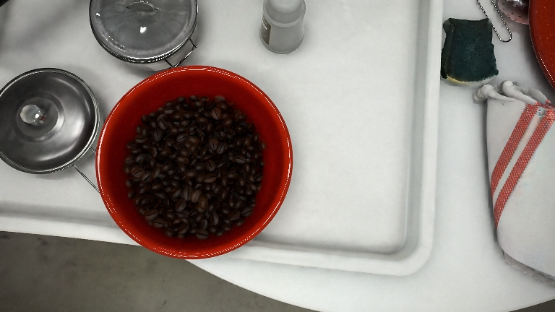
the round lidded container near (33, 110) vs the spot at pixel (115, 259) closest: round lidded container near (33, 110)
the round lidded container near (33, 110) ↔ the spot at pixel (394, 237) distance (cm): 34.3
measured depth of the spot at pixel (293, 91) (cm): 39.2
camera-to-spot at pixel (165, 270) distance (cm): 106.1
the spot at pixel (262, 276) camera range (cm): 36.5
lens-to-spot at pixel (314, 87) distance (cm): 39.3
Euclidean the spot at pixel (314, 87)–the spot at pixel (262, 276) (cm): 19.2
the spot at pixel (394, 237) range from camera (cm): 37.2
